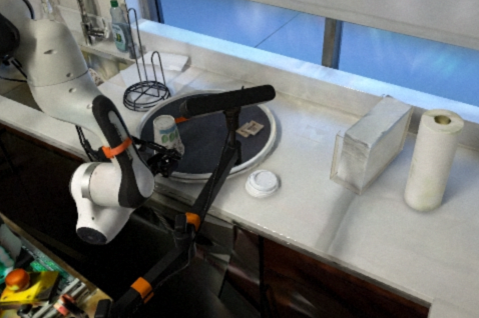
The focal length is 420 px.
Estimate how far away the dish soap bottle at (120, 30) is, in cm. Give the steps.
True span ≈ 19.9 cm
Edges: (117, 7), (124, 52)
Span in pixels = √((124 − 117)² + (52 − 7)²) = 46 px
Distance from the camera = focal length × true span ÷ span in pixels = 420 × 19.9 ÷ 46 = 181.7 cm
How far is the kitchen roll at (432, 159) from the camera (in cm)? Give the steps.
True span ≈ 10.0 cm
Edges: (413, 154), (451, 165)
Span in pixels = √((451 − 413)² + (165 − 154)²) = 40 px
Distance from the camera = focal length × true span ÷ span in pixels = 420 × 10.0 ÷ 40 = 105.0 cm
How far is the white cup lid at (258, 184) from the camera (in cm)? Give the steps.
True span ≈ 9.5 cm
Edges: (245, 184), (278, 184)
Span in pixels = 278 − 245 = 33 px
Distance from the camera = focal length × true span ÷ span in pixels = 420 × 9.5 ÷ 33 = 120.9 cm
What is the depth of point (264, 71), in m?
1.61
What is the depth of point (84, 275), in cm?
191.6
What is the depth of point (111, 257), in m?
1.75
